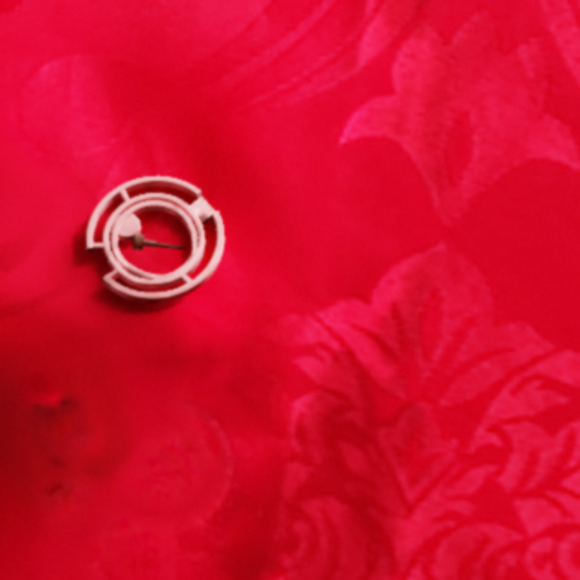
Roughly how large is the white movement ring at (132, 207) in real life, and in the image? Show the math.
Actual size ≈ 2.7 cm
Edges: (108, 263), (215, 209)
Size in the image = √((215 − 108)² + (263 − 209)²) = 120 px
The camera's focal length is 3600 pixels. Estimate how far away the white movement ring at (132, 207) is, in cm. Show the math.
Depth = focal length × actual size / size in the image = 3600 × 2.7 / 120 = 81.0 cm
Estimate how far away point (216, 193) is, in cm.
80.7
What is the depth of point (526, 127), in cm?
81.1
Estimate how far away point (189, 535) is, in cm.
77.3
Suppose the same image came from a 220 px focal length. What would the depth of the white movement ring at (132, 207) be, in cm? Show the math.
Depth = focal length × actual size / size in the image = 220 × 2.7 / 120 = 5.0 cm
